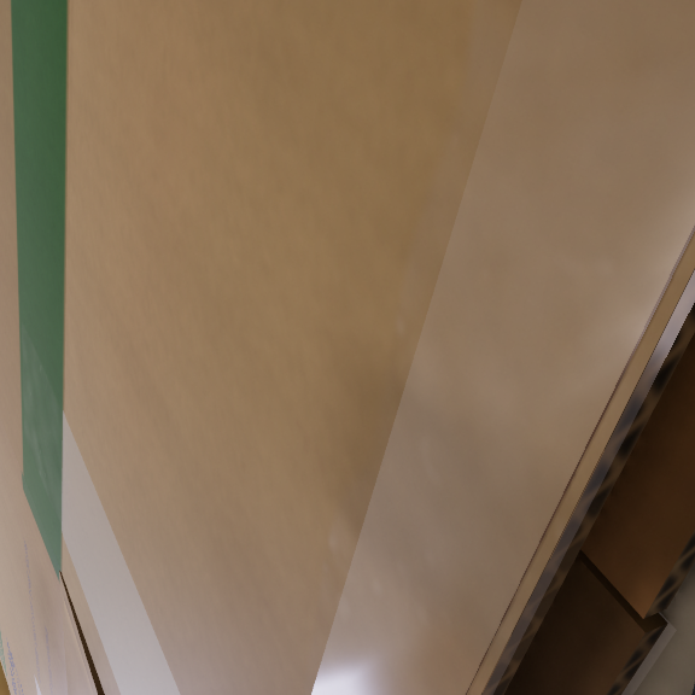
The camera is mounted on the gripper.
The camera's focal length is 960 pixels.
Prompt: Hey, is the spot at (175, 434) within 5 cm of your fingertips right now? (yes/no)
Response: No

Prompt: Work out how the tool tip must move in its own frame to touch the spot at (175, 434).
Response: Left by 0.8 cm; down by 2.0 cm; forward by 7.4 cm

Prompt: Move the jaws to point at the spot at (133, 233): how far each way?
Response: Left by 1.5 cm; up by 1.1 cm

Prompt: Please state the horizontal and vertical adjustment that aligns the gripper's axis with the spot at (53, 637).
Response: Left by 6.1 cm; down by 16.5 cm

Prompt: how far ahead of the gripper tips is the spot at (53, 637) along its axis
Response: ~19.3 cm

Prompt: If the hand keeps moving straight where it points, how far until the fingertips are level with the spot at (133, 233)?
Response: ~9.1 cm

